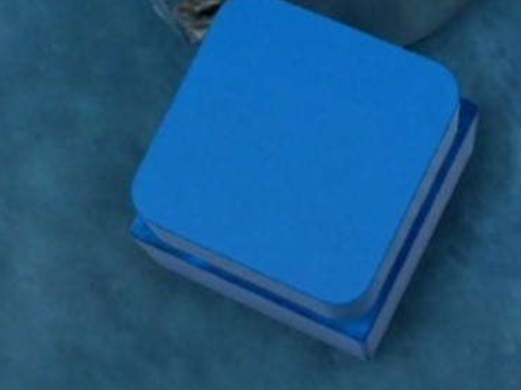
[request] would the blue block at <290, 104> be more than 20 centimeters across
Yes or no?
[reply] no
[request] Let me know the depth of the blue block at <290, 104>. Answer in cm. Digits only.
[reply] 27.2
